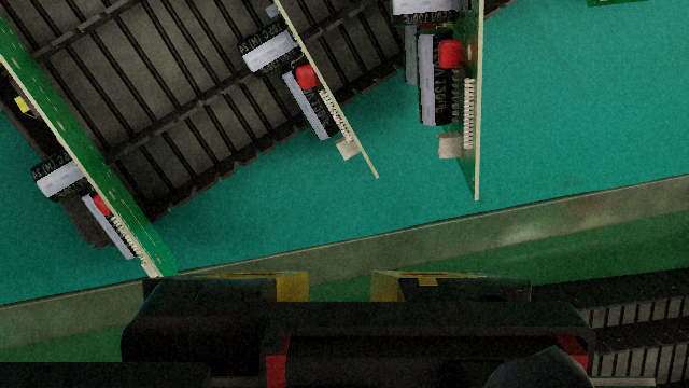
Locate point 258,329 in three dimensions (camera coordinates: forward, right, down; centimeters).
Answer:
(8.9, -1.3, 2.0)

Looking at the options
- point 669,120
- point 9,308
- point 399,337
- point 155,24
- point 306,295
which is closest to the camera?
point 399,337

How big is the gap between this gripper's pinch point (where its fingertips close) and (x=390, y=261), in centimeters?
21.8

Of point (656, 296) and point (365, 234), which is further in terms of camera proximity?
point (656, 296)

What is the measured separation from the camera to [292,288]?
0.139 m

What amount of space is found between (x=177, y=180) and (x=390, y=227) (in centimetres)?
13.7

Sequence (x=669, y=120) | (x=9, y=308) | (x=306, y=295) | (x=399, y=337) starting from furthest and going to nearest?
(x=669, y=120) → (x=9, y=308) → (x=306, y=295) → (x=399, y=337)

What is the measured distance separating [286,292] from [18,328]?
298 mm

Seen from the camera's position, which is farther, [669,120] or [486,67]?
[669,120]

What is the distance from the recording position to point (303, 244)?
1.231 feet

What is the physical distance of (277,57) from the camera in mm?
285

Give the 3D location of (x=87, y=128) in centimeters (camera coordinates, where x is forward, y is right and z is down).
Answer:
(32.1, -14.0, -3.5)

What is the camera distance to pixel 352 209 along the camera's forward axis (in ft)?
1.229

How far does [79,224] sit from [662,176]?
14.93 inches

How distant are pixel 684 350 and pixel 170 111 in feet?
1.406

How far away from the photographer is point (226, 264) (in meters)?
0.371

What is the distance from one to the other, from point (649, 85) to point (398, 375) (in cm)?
37.6

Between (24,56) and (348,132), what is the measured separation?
0.154 meters

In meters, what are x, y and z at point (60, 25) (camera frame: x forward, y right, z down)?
(0.303, -0.146, -0.087)

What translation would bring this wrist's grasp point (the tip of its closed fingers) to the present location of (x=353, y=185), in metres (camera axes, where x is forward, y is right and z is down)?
(0.193, 0.007, -0.035)

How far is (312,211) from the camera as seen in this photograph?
0.370 metres

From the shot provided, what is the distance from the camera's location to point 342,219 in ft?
1.231

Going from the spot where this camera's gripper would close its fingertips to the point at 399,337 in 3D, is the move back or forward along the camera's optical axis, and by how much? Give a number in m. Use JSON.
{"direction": "back", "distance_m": 0.092}

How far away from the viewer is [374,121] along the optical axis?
1.179 feet

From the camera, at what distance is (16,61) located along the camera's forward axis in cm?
25.3

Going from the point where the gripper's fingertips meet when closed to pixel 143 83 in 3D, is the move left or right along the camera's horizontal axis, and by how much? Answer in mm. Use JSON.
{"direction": "left", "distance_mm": 107}

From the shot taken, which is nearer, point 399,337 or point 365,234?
point 399,337
